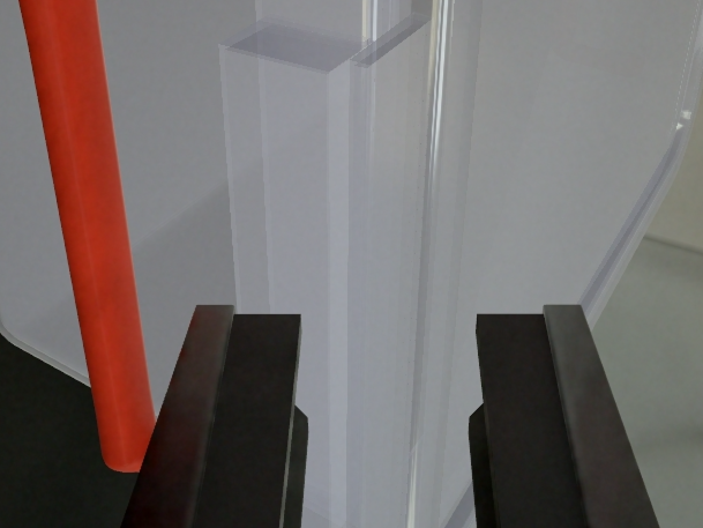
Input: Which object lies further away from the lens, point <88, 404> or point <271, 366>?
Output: point <88, 404>
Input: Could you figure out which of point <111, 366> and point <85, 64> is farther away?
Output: point <111, 366>
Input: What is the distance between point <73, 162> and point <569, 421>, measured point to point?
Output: 68 millimeters
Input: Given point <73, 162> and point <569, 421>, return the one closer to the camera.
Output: point <569, 421>
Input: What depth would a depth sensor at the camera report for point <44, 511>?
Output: 234 millimeters
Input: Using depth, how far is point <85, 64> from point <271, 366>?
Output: 45 millimeters
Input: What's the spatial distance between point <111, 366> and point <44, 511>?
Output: 105 millimeters
